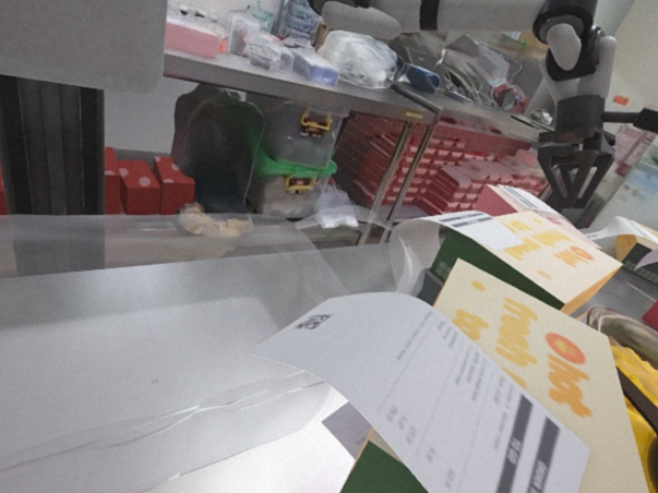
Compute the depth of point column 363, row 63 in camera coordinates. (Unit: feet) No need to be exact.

5 feet, roughly.

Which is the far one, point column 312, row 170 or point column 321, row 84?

The more distant is point column 312, row 170.

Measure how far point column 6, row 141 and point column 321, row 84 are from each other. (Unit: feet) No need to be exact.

Approximately 4 feet.

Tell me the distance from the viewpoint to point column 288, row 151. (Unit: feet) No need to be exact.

About 5 feet.

